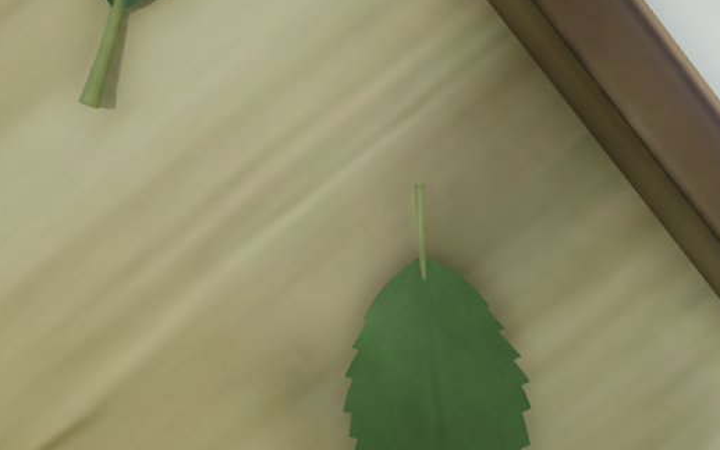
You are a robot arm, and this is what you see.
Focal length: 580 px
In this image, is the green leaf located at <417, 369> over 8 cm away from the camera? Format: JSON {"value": true}
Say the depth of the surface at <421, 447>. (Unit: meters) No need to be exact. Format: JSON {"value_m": 0.13}
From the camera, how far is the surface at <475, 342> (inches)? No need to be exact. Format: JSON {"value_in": 5}
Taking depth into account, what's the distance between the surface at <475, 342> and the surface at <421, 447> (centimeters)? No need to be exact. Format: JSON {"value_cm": 3}
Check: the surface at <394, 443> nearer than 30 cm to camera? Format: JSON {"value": true}
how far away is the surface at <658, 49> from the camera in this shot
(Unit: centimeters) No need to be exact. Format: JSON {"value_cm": 10}
